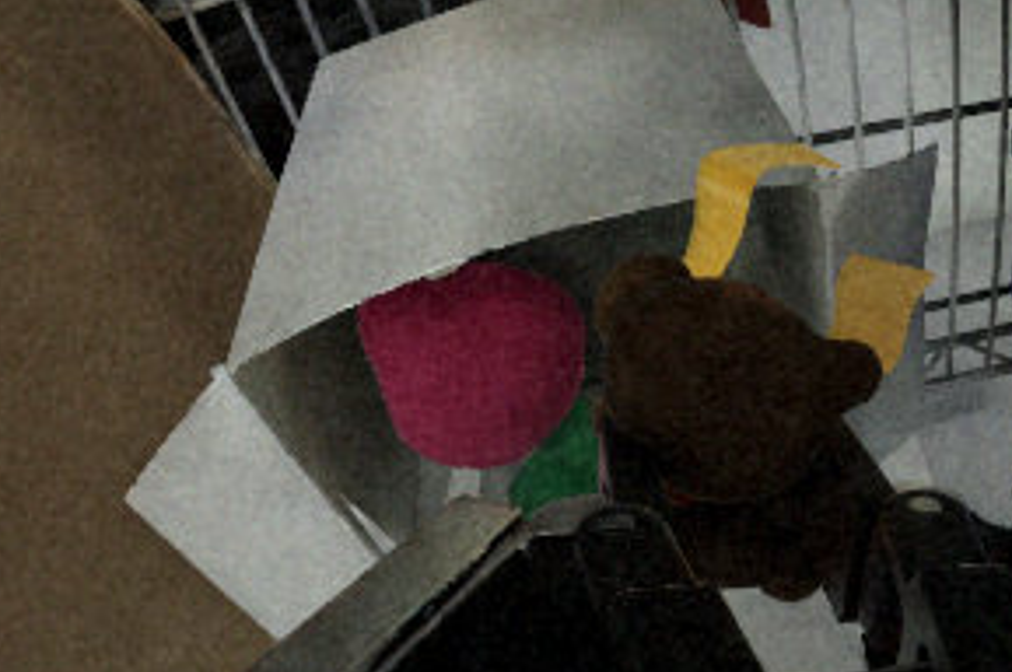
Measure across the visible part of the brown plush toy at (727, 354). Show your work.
True size ≈ 4.6 cm
Edges: (595, 306), (860, 404)
Size in pixels = √((860 − 595)² + (404 − 306)²) = 283 px
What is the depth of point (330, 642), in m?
0.092
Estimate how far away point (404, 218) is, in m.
0.232
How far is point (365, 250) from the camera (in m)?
0.231
